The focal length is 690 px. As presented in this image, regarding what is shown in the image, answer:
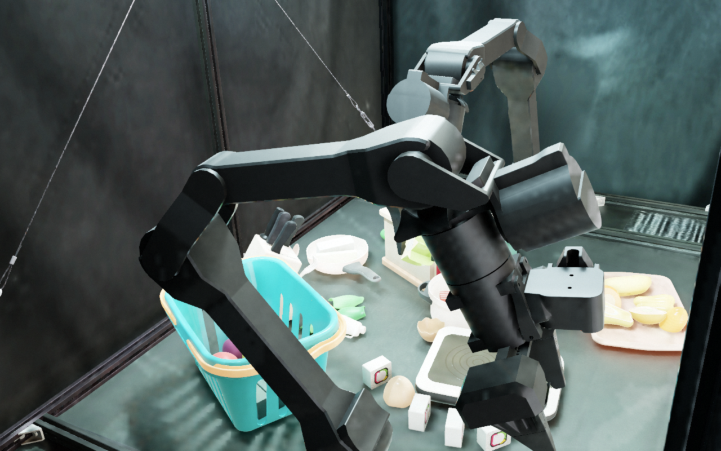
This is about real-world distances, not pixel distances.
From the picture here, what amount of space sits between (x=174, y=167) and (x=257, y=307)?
0.494m

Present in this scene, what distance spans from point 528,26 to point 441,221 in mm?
1087

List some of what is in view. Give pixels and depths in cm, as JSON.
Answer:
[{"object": "white frying pan", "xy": [339, 268], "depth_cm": 121.9}, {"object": "toy food", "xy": [622, 315], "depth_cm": 105.1}, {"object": "small white block", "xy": [417, 422], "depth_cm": 86.7}]

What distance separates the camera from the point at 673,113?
1363 millimetres

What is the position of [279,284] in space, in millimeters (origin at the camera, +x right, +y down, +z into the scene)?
(-120, 87, 1020)

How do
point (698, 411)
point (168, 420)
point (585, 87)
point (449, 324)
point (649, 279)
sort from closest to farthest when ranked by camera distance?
point (698, 411) → point (168, 420) → point (449, 324) → point (649, 279) → point (585, 87)

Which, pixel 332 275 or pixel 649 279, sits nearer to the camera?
pixel 649 279

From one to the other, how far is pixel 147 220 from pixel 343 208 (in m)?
0.549

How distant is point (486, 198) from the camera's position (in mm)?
487

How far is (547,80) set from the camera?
4.934 feet

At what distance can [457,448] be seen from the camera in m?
0.844

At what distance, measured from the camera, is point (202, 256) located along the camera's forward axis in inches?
24.44

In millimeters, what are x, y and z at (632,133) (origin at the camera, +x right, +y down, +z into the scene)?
(569, -191, 1442)

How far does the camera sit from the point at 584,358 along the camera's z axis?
0.993 metres

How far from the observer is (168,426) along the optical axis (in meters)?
0.902

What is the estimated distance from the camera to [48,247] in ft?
2.948

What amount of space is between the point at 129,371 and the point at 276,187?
0.579 metres
